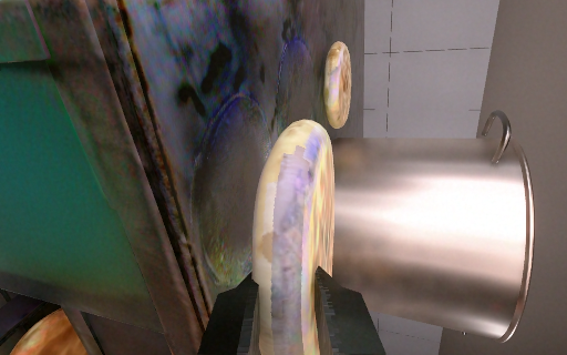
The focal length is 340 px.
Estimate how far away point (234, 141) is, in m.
0.238
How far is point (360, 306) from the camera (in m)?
0.097
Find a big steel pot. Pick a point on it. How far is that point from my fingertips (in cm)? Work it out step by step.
Where the fingertips would meet: pixel (287, 269), depth ~ 14.1 cm
Big steel pot: pixel (423, 213), depth ~ 41.1 cm
Ahead = object depth - fingertip depth = 41.1 - 14.1 = 27.0 cm
Right of the fingertips ~ 16.8 cm
Down from the fingertips ~ 0.6 cm
Total distance = sqrt(ahead**2 + right**2 + down**2) = sqrt(27.0**2 + 16.8**2 + 0.6**2) = 31.8 cm
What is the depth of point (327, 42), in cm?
46.9
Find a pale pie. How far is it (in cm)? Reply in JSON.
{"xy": [287, 244], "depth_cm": 10.9}
